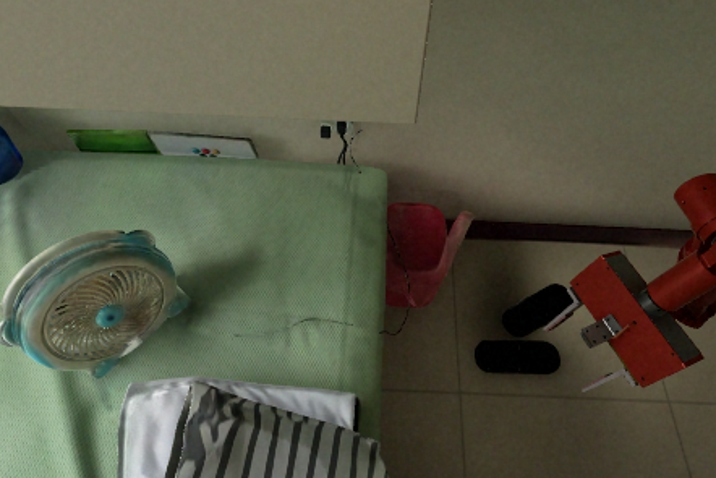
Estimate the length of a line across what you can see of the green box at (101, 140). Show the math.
Real span ≈ 20.6 cm
Edges: (69, 139), (153, 142)
Span in pixels = √((153 - 69)² + (142 - 139)²) = 84 px
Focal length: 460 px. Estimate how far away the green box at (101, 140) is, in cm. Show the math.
Depth = focal length × real span / span in pixels = 460 × 20.6 / 84 = 112.8 cm
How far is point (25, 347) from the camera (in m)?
0.734
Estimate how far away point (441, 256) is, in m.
1.215
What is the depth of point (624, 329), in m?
0.601
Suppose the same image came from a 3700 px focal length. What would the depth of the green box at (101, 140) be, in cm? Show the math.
Depth = focal length × real span / span in pixels = 3700 × 20.6 / 84 = 907.4 cm
